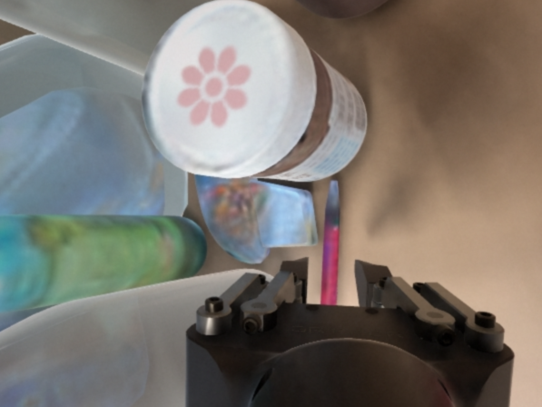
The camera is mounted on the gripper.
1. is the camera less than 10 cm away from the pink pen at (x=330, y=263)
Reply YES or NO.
NO.
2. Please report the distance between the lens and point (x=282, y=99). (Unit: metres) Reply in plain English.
The distance between the lens and point (x=282, y=99) is 0.163 m.
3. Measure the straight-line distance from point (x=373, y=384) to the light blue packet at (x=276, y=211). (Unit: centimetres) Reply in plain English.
The Euclidean distance from point (x=373, y=384) to the light blue packet at (x=276, y=211) measures 19.6 cm.
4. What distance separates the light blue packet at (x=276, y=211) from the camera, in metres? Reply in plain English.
The range from the camera to the light blue packet at (x=276, y=211) is 0.268 m.
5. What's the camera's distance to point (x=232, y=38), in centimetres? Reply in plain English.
The depth of point (x=232, y=38) is 17.8 cm.
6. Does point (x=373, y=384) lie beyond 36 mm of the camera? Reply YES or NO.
YES.
